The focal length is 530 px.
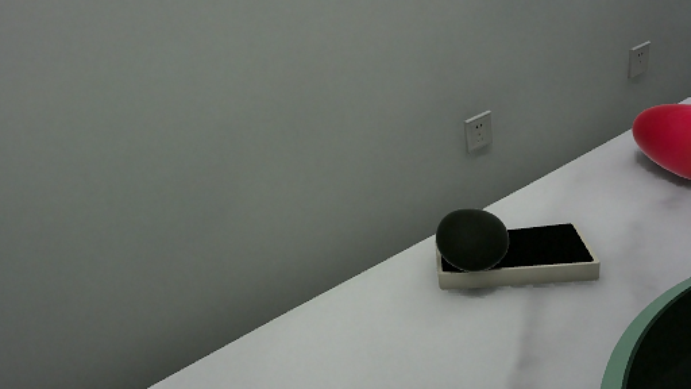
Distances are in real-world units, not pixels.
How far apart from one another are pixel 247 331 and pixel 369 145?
22.80 inches

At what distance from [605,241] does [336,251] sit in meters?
1.078

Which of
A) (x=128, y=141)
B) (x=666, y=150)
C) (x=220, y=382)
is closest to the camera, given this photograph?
(x=220, y=382)

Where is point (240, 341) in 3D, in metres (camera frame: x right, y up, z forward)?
(-0.073, -0.103, 0.369)

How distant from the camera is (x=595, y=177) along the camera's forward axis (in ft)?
1.513

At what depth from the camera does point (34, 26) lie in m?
0.927

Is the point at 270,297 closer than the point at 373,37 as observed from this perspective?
No

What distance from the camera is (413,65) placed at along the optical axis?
1.365 m

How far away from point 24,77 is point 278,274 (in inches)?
28.12

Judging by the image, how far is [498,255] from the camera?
1.160ft

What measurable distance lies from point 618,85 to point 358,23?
109.3 centimetres

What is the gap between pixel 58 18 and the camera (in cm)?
94.1

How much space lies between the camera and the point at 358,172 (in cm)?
138.5

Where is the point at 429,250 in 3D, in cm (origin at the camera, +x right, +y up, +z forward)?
(6.7, -4.4, 41.7)

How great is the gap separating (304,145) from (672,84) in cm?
155.5

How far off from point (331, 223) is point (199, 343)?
1.467 feet

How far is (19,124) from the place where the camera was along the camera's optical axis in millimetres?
963

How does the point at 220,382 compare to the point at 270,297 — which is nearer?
the point at 220,382

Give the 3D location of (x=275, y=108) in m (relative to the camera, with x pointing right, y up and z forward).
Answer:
(-0.160, 0.197, 1.209)

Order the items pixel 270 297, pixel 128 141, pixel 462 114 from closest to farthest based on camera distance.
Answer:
1. pixel 128 141
2. pixel 270 297
3. pixel 462 114

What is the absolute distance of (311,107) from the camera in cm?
125.3

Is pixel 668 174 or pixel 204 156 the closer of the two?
pixel 668 174

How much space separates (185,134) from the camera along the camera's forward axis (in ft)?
3.683
